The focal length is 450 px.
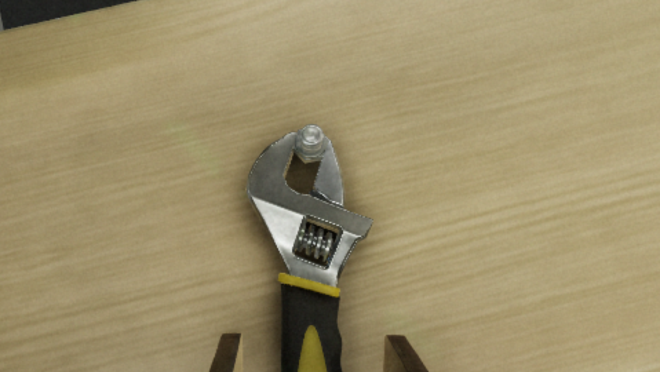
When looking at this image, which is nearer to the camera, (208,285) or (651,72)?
(208,285)

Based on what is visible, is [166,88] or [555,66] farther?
[555,66]

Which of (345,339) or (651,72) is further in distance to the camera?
(651,72)

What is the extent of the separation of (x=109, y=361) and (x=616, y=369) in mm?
216

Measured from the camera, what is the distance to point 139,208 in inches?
7.64

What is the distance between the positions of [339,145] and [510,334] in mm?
110

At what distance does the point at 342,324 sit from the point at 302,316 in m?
0.02

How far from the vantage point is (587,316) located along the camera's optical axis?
207 millimetres

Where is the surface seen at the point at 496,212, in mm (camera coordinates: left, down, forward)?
(-73, 12, 212)

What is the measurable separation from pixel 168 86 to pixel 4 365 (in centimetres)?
14.2

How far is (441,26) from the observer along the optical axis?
0.23 m

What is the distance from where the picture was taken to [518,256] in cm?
20.9

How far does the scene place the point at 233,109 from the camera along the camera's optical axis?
0.21 m

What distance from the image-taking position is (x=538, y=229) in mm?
212

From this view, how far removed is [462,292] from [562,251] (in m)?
0.05

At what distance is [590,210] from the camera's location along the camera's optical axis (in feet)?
0.71

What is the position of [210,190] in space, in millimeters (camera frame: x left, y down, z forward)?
(55, 2, 199)

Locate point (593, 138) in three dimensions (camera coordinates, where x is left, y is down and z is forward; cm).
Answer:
(-11.9, -2.1, 22.4)

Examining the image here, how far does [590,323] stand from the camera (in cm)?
20.6

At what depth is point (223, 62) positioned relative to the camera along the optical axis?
0.21 m
